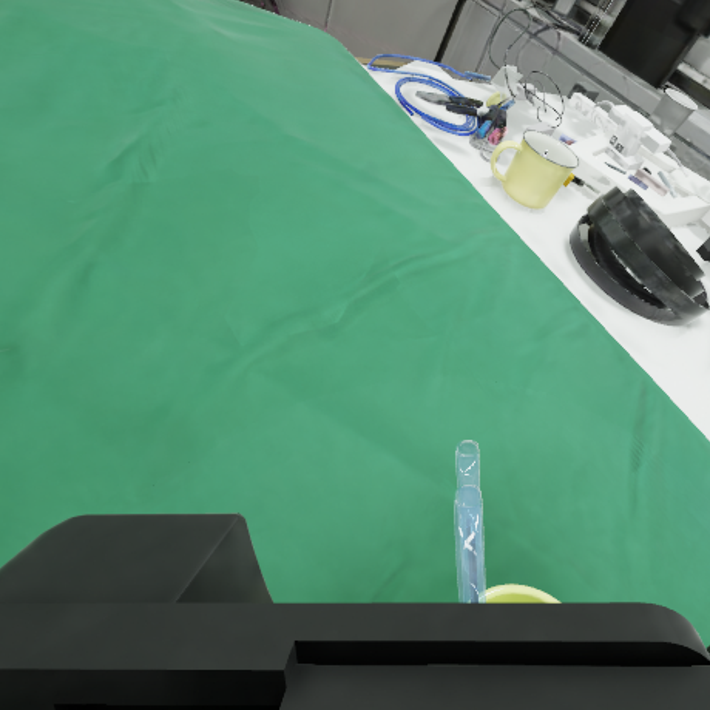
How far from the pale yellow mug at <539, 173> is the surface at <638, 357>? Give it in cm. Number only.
29.4
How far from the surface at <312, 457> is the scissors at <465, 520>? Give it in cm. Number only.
18.7
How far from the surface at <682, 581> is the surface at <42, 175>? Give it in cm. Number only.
59.6
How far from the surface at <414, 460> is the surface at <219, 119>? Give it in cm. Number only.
43.8
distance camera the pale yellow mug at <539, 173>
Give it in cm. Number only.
60.2
